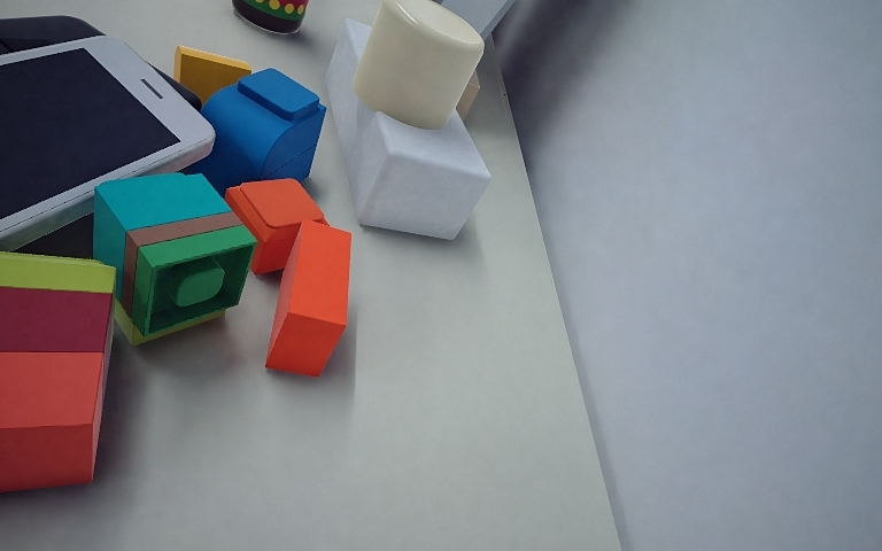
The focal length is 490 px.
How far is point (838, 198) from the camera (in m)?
0.18
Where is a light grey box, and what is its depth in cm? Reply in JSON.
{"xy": [426, 193], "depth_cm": 24.9}
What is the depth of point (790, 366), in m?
0.17
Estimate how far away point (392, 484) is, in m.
0.17
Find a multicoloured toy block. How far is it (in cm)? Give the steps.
Position in the image: (180, 226)
Edges: (149, 175), (198, 318)
Apparent size = sqrt((198 - 149)^2 + (318 - 175)^2) = 151 px
Actual size ≈ 4.7 cm
Distance from the camera = focal length * actual size / apparent size = 490 * 4.7 / 151 = 15.3 cm
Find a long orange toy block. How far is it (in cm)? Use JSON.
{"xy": [306, 305], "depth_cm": 15.9}
